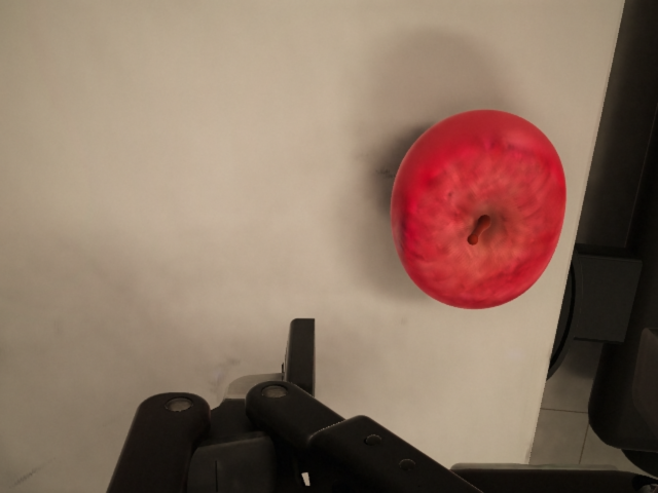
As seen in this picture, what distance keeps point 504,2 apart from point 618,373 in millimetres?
614

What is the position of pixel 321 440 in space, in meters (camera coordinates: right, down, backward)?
(-0.001, 0.033, -0.131)

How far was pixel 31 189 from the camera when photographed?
339mm

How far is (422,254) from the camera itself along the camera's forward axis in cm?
28.1

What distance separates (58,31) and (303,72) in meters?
0.104

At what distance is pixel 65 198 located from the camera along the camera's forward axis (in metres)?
0.340

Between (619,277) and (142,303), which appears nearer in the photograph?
(142,303)

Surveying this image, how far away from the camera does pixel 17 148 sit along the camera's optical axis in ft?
1.094

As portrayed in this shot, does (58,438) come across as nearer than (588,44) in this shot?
No

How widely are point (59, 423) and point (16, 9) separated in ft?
0.643

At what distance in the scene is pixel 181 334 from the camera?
0.360 m

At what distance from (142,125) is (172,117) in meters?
0.014

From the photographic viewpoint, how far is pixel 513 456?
37.6cm

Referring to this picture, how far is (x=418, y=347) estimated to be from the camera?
1.177ft

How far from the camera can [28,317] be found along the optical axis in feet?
1.178

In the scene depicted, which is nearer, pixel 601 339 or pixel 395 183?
pixel 395 183

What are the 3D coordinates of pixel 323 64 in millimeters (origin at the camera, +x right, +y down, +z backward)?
(-2, -76, -319)
